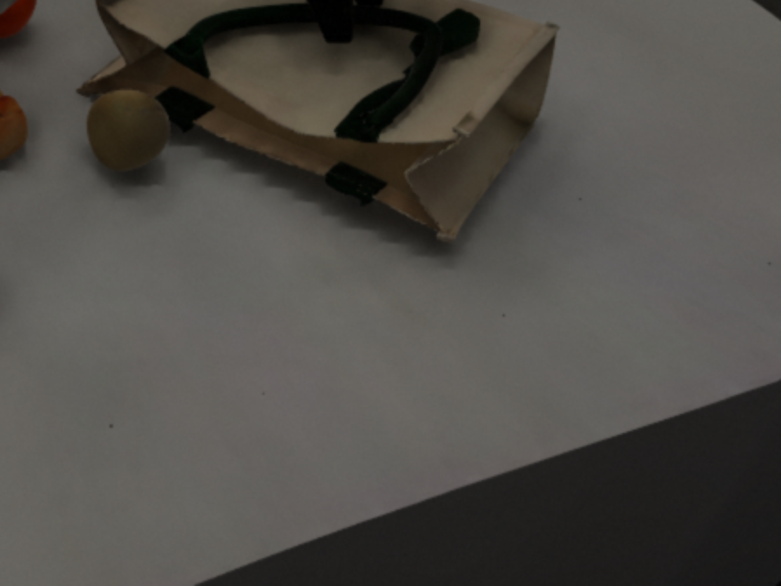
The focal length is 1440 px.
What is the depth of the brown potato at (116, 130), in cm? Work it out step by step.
Physical size ≈ 6.0 cm
Edges: (87, 130), (170, 130)
Size in pixels = 170 − 87 = 83 px
Distance = focal length × physical size / size in pixels = 1440 × 6.0 / 83 = 104.1 cm
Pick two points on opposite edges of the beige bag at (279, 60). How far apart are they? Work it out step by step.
Physical size ≈ 36.1 cm
Edges: (96, 0), (523, 140)
Size in pixels = √((523 − 96)² + (140 − 0)²) = 449 px
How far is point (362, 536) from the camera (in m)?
0.831
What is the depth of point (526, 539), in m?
0.933
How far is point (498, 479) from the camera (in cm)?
87.0
